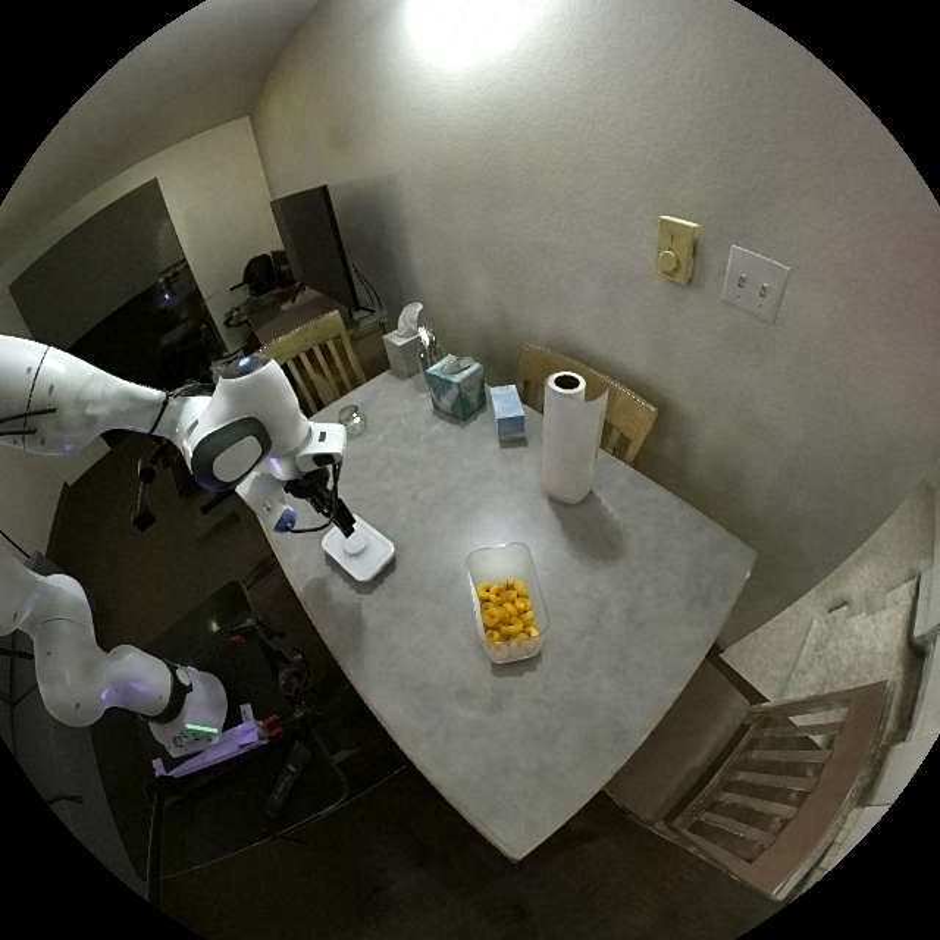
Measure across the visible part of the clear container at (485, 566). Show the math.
Physical size ≈ 10.4 cm
Opposite edges: (472, 609), (543, 595)
Apparent size = √((543 - 472)² + (609 - 595)²) = 72 px
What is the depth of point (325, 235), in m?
1.377
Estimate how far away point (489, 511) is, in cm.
79.3
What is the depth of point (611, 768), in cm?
42.4
